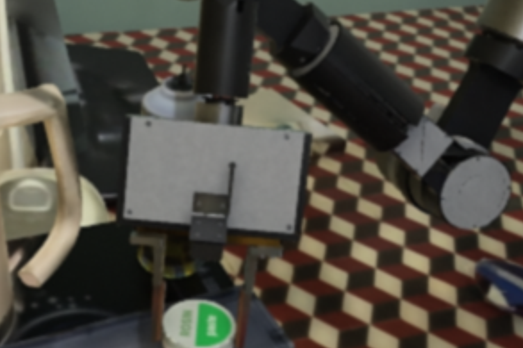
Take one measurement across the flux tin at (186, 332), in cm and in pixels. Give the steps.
Actual size ≈ 5.9 cm
Endpoints: (161, 332), (235, 332)
Apparent size = 235 - 161 = 74 px
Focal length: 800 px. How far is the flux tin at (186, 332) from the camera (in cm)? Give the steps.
Depth = focal length × actual size / apparent size = 800 × 5.9 / 74 = 63.8 cm
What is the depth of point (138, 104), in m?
2.302
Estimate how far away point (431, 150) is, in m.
0.733
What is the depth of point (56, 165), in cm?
69.8
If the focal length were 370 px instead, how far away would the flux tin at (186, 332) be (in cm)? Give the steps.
Depth = focal length × actual size / apparent size = 370 × 5.9 / 74 = 29.5 cm
